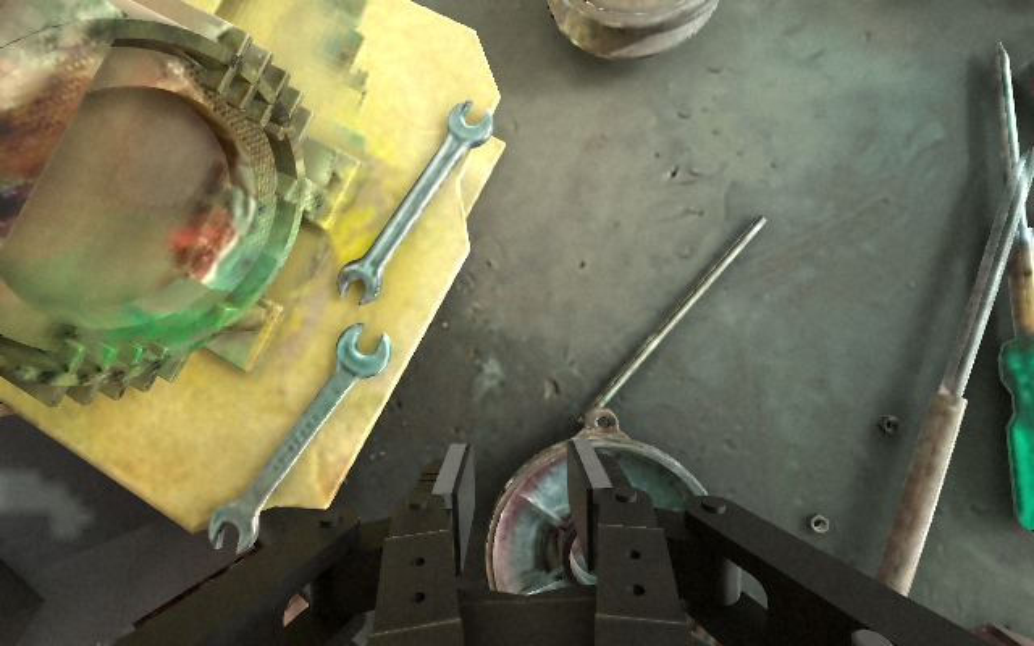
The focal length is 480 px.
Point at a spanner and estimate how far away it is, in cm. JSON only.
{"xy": [370, 365], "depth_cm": 20.4}
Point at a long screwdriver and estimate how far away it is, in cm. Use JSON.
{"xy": [929, 457], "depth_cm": 20.8}
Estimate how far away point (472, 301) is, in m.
0.257
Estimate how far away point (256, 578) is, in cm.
8.6
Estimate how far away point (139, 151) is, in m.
0.145
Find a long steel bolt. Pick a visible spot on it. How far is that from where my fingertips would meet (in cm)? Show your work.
Where the fingertips would meet: at (520, 478), depth: about 15.0 cm
Long steel bolt: at (721, 262), depth: about 23.6 cm
Ahead = object depth - fingertip depth = 23.6 - 15.0 = 8.6 cm
Right of the fingertips: about 10.0 cm
Down from the fingertips: about -7.9 cm
Straight-line distance = sqrt(ahead^2 + right^2 + down^2) = sqrt(8.6^2 + 10.0^2 + (-7.9)^2) = 15.4 cm
